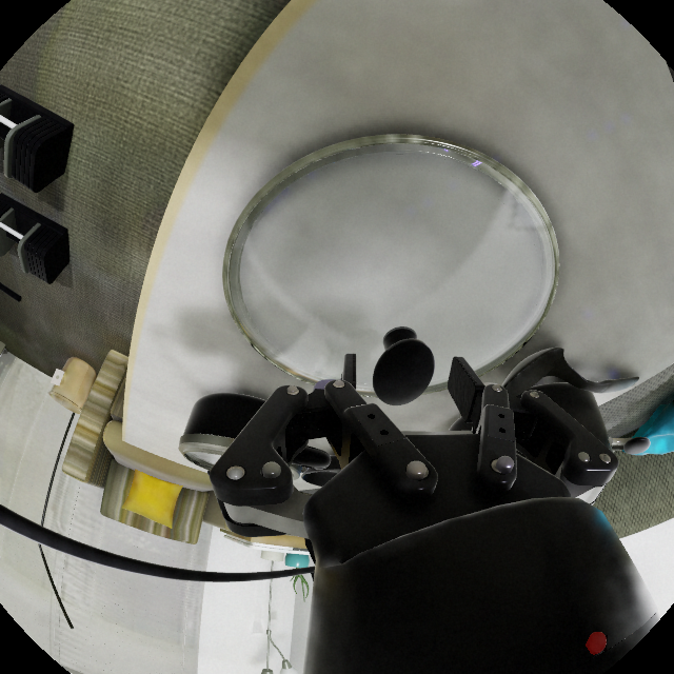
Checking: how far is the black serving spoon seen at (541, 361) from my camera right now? 233 mm.
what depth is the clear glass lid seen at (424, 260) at 134 mm.
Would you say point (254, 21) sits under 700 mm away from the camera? Yes.
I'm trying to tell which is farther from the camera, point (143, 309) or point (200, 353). Point (200, 353).
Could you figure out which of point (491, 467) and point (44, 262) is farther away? Point (44, 262).
